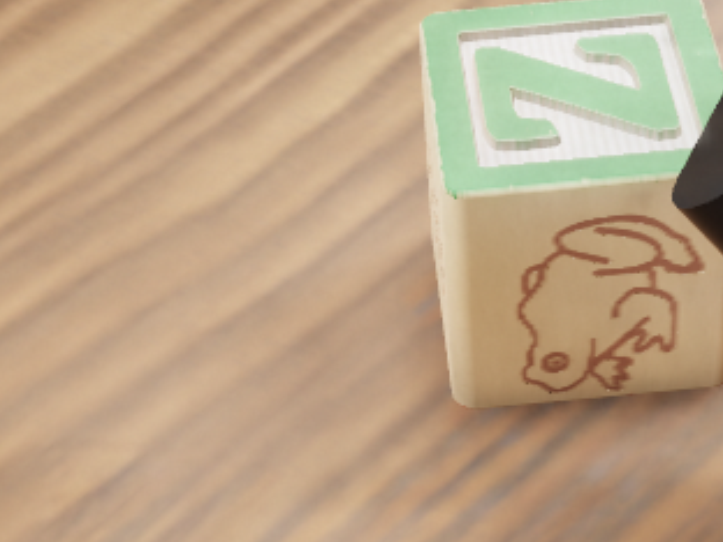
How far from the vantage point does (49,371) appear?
21.3 centimetres

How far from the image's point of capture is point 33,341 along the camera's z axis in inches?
8.51

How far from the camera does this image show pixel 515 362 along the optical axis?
0.20 m

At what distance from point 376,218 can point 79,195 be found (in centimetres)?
3.7

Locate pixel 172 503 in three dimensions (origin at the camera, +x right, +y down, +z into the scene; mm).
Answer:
(-19, 24, 197)

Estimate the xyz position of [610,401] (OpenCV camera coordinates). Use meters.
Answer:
(0.026, 0.014, 0.203)

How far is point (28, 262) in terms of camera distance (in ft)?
0.74

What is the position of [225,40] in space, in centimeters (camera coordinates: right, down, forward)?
(-1.8, -3.0, 25.6)

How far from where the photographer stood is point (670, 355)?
199 mm

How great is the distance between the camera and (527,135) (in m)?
0.19

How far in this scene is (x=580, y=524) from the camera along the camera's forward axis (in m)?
0.19

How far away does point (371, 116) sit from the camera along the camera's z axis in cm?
24.2

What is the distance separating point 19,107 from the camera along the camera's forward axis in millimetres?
248
